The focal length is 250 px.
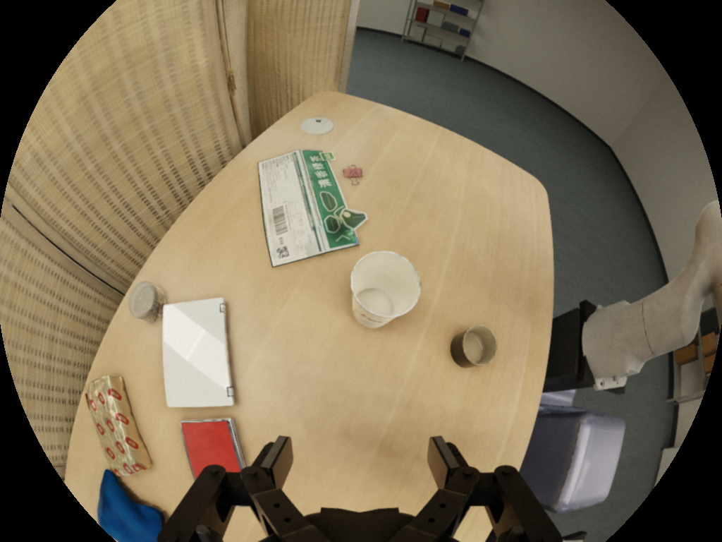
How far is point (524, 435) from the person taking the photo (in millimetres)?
272

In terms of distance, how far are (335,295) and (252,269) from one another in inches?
4.99

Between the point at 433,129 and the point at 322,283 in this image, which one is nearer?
the point at 322,283

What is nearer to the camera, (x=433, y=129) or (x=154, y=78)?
(x=154, y=78)

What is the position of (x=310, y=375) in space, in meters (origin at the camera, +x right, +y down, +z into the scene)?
(-0.063, 0.130, 0.289)

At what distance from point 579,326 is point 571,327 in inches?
0.78

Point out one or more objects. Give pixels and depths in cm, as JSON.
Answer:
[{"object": "gold snack package", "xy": [107, 399], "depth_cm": 19.1}, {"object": "small cup", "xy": [464, 354], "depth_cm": 28.4}, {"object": "white flat case", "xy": [191, 376], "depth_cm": 24.7}, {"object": "white paper cup", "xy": [382, 276], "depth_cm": 31.2}]

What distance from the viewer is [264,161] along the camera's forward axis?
1.409ft

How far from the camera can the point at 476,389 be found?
301mm

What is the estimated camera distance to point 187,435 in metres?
0.22

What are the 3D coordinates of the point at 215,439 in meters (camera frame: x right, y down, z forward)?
(-0.178, 0.206, 0.223)

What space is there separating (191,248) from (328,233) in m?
0.23

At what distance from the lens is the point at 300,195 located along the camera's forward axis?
1.298 ft

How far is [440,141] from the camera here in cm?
53.4

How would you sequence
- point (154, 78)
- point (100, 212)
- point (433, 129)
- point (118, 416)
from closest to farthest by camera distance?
point (118, 416), point (154, 78), point (100, 212), point (433, 129)

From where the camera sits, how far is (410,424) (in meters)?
0.28

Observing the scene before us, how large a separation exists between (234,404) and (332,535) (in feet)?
0.87

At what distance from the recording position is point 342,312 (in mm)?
330
